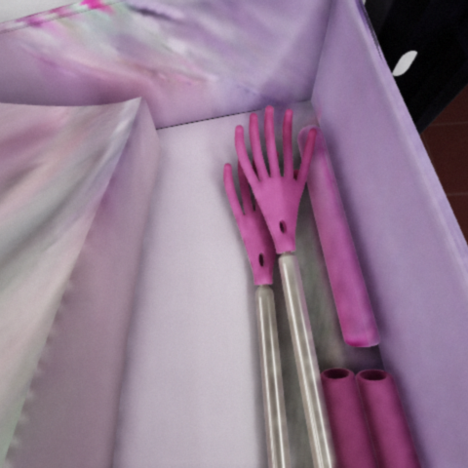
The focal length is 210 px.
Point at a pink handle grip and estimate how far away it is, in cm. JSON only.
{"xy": [341, 274], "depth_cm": 8.4}
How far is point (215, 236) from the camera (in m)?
0.105
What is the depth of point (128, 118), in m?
0.080
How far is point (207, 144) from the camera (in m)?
0.121
